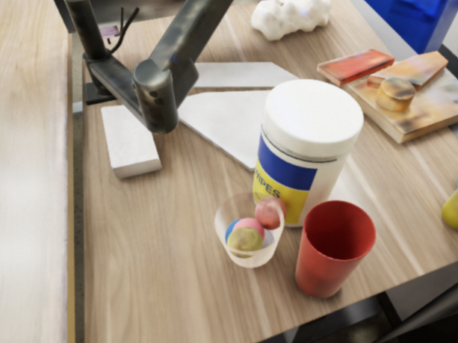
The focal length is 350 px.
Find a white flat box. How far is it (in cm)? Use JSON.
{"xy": [141, 155], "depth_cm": 57.2}
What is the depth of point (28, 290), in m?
0.424
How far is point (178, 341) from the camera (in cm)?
43.4
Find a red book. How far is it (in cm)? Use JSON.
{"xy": [370, 60], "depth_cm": 76.0}
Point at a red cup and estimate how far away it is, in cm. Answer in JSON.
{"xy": [326, 234], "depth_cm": 47.7}
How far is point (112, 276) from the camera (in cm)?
47.8
